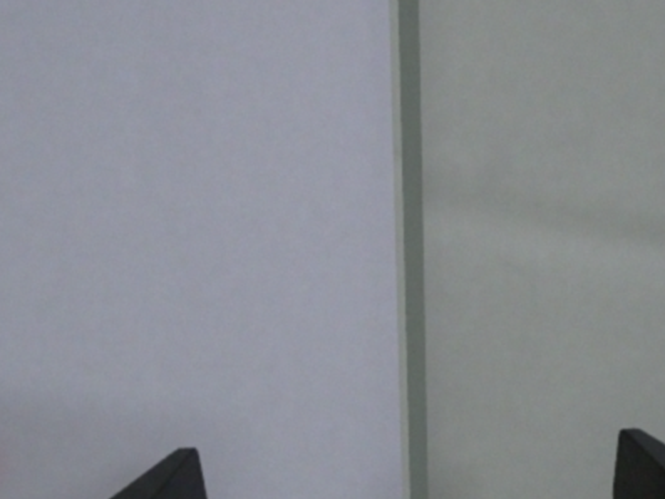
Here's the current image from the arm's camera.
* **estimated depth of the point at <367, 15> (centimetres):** 14
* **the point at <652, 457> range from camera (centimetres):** 9
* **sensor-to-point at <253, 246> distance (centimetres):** 14
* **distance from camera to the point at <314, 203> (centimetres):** 14
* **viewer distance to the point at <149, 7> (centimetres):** 13
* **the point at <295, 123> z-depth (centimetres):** 14
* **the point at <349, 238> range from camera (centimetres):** 14
